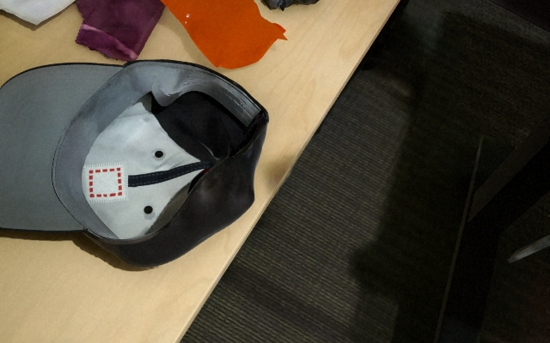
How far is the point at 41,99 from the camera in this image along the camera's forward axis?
2.123 ft

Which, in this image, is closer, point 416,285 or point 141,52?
point 141,52

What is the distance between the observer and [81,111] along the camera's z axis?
25.57 inches

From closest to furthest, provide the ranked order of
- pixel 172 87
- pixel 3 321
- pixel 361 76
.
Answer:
pixel 3 321, pixel 172 87, pixel 361 76

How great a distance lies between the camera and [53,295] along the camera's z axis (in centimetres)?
59.0

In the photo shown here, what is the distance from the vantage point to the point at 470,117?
1715mm

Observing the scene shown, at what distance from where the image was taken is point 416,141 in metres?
1.657

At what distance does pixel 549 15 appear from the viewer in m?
1.862

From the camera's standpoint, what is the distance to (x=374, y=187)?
5.185ft

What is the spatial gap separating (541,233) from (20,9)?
126.8cm

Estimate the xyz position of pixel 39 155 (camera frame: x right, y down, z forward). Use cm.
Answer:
(-21.2, -1.4, 63.8)

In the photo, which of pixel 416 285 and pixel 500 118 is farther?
pixel 500 118

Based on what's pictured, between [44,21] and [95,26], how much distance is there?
0.171ft

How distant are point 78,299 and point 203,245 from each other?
0.379 feet

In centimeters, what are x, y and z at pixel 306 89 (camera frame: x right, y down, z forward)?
(3.2, -8.5, 73.0)

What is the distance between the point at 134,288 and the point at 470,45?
4.708ft

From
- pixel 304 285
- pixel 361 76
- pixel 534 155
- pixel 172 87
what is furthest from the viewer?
pixel 361 76

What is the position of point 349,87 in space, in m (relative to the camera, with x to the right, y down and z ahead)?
(0.179, -0.204, 1.700)

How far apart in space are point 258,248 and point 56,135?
2.824ft

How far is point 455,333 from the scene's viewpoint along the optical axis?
4.435 feet

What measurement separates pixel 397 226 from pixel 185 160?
966mm

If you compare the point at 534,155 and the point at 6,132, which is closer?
the point at 6,132

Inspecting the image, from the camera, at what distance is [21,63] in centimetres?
69.0
